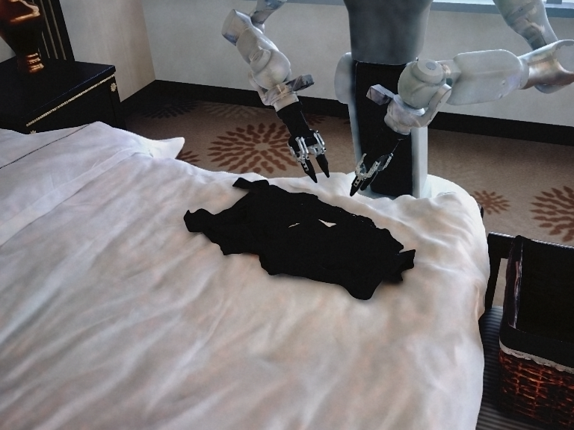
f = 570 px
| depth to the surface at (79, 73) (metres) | 2.35 |
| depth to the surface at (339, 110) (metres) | 3.24 |
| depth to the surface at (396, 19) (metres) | 1.40 |
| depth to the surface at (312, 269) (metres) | 1.17 |
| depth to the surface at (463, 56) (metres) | 1.19 |
